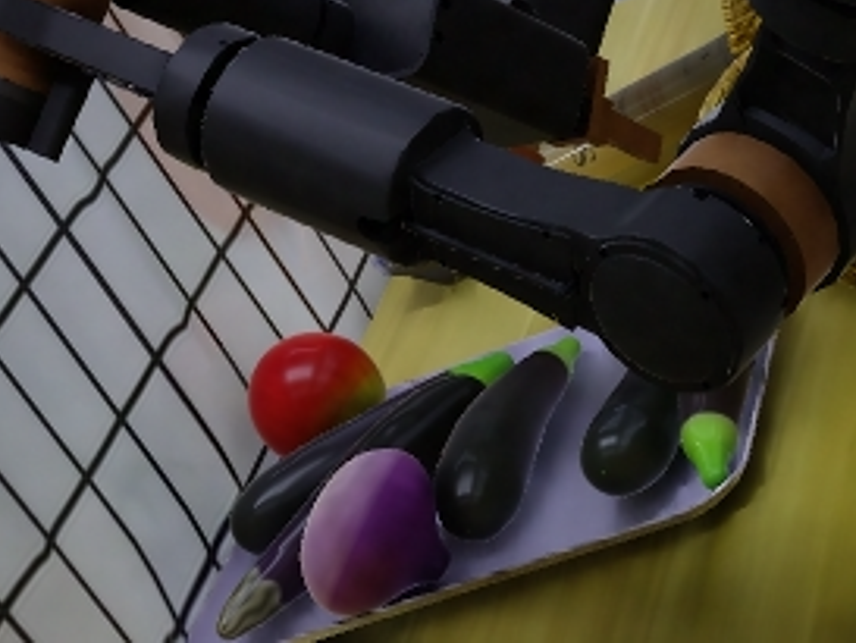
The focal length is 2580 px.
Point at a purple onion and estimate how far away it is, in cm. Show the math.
Pixel: (368, 541)
Edge pixels: (345, 464), (391, 601)
Span in the image = √((391 - 345)² + (601 - 464)²) = 145 px
True span ≈ 6.5 cm
Distance from the camera = focal length · true span / span in the image = 2580 · 6.5 / 145 = 115.7 cm
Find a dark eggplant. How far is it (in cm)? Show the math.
Pixel: (503, 415)
Edge pixels: (461, 416), (539, 447)
Span in the image = √((539 - 461)² + (447 - 416)²) = 84 px
True span ≈ 4.0 cm
Distance from the camera = focal length · true span / span in the image = 2580 · 4.0 / 84 = 122.9 cm
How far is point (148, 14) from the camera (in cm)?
103.8
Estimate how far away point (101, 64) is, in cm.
97.8
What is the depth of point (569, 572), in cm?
113.9
